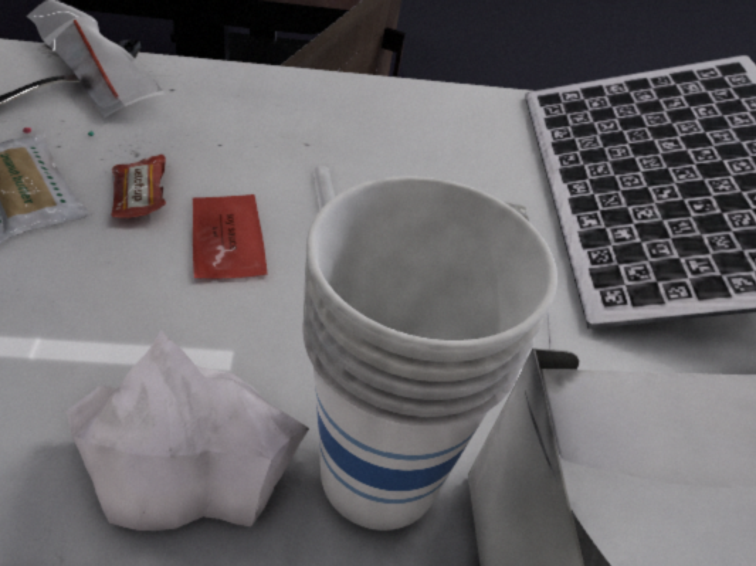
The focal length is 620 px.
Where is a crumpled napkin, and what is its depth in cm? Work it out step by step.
Location: (149, 470)
Edge pixels: (85, 395), (265, 506)
Size in the image = √((265 − 85)² + (506 − 395)²) = 211 px
True size ≈ 10.3 cm
Distance = focal length × true size ÷ size in the image = 620 × 10.3 ÷ 211 = 30.3 cm
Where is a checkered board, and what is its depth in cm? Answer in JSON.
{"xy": [674, 166], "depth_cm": 49.5}
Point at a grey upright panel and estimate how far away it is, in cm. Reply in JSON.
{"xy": [502, 473], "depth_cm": 27.9}
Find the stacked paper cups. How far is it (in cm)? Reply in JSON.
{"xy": [385, 403], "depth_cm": 22.0}
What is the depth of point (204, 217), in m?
0.45
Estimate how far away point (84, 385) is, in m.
0.35
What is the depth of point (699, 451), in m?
0.23
